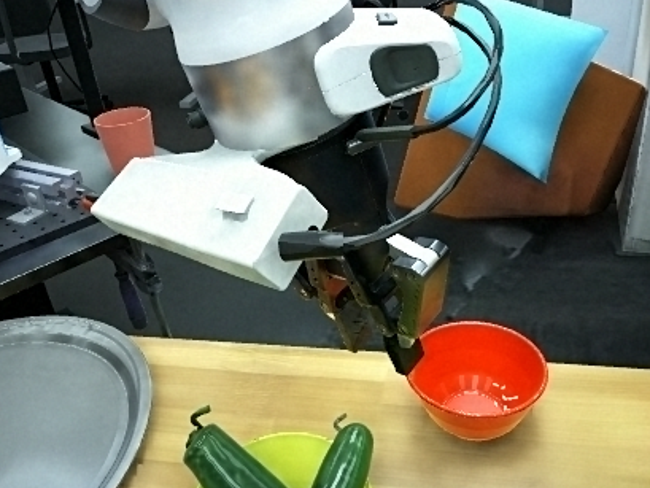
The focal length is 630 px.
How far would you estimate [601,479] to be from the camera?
45.5 cm

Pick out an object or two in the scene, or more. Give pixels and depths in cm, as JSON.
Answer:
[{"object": "dark green pepper", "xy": [348, 460], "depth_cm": 40.3}, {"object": "red bowl", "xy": [490, 401], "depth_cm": 52.7}]

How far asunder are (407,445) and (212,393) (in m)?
0.18

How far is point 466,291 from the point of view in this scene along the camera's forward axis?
1950 millimetres

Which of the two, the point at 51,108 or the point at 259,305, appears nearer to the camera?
the point at 51,108

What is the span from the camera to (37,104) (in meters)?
1.31

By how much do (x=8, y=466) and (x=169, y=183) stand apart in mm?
351

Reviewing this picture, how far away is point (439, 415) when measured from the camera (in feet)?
1.54

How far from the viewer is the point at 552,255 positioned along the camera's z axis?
2.08 metres

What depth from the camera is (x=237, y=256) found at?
0.24 m

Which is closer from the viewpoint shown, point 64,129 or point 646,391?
point 646,391

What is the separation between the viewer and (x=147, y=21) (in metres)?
0.32

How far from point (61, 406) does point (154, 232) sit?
36.3cm

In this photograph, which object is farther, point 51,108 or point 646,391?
point 51,108

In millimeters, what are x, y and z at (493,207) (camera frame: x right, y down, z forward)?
(596, -130, 2214)

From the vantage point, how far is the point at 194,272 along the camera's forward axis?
7.217ft

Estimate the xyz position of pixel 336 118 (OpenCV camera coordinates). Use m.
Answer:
(0.005, -0.059, 0.296)

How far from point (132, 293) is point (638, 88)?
1.54m
